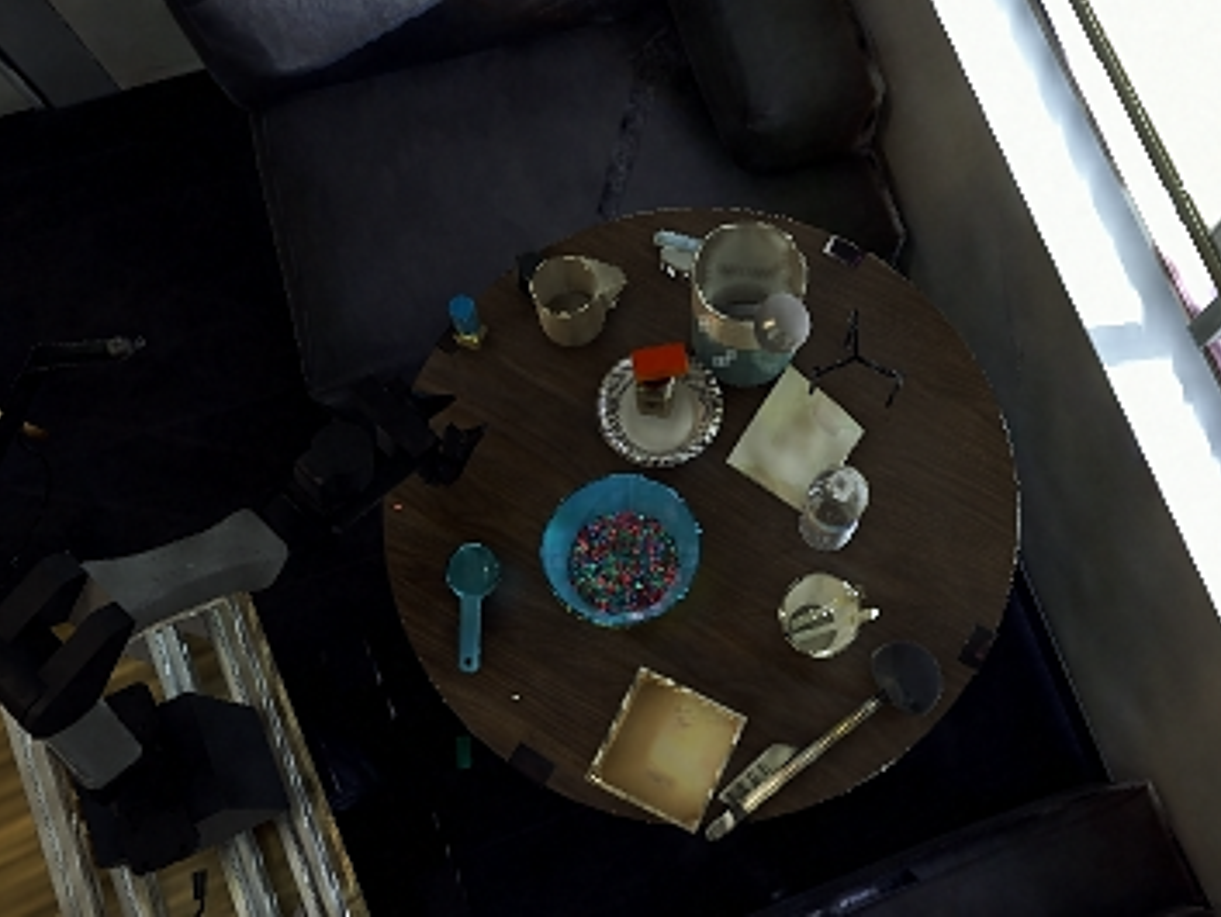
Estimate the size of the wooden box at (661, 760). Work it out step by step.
Real span ≈ 13.8 cm
Edge pixels: (639, 806), (696, 692)
Span in pixels = √((696 − 639)² + (806 − 692)²) = 127 px
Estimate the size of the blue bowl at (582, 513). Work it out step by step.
Real span ≈ 17.4 cm
Edge pixels: (565, 605), (675, 495)
Span in pixels = √((675 − 565)² + (605 − 495)²) = 156 px
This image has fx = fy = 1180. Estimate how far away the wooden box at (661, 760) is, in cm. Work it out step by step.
Depth = focal length × real span ÷ span in pixels = 1180 × 13.8 ÷ 127 = 128.2 cm
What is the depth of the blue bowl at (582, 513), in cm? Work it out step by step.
Depth = focal length × real span ÷ span in pixels = 1180 × 17.4 ÷ 156 = 131.6 cm
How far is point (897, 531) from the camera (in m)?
1.42
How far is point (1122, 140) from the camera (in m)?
1.82
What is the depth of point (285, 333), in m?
2.55
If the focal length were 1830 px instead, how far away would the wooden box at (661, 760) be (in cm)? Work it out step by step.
Depth = focal length × real span ÷ span in pixels = 1830 × 13.8 ÷ 127 = 198.9 cm
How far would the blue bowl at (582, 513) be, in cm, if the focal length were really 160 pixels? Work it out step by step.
Depth = focal length × real span ÷ span in pixels = 160 × 17.4 ÷ 156 = 17.8 cm
